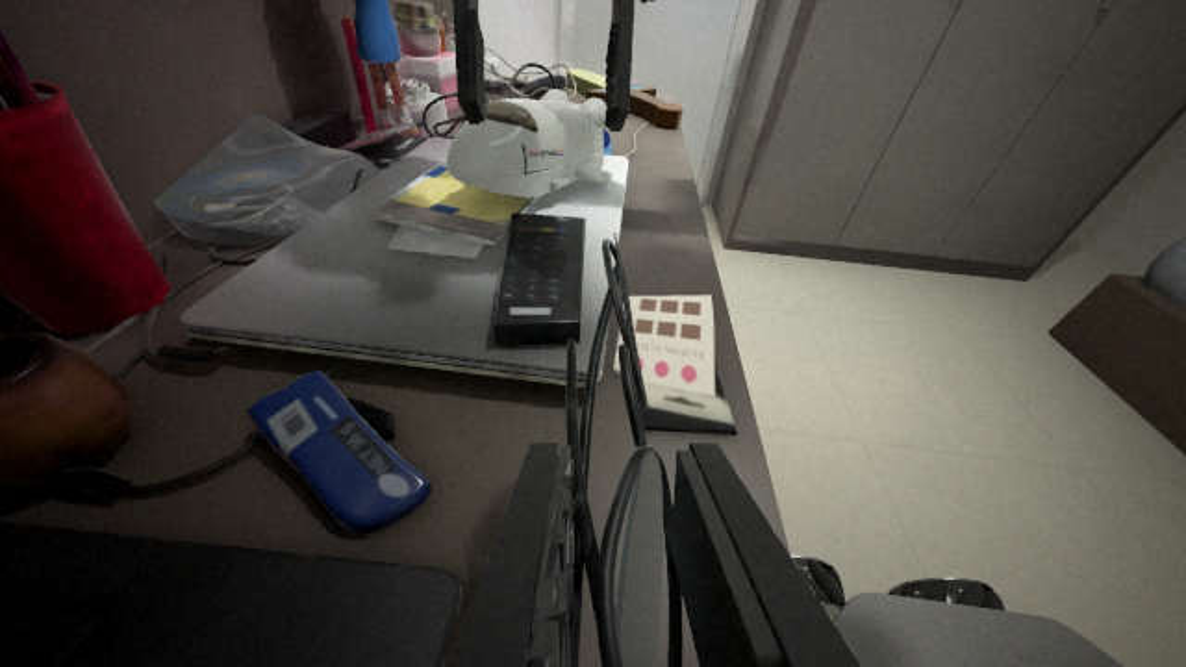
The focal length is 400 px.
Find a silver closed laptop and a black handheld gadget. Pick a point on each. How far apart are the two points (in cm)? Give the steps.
Silver closed laptop: at (427, 299), depth ≈ 25.9 cm
Black handheld gadget: at (530, 308), depth ≈ 23.3 cm
Offset in the image plane ≈ 7.1 cm
Depth offset = 25.9 − 23.3 = 2.6 cm
Distance = √(offset in the image plane² + depth offset²) = √(7.1² + 2.6²) = 7.6 cm
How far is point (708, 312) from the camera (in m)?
0.301
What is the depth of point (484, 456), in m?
0.205
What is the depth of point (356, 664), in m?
0.132
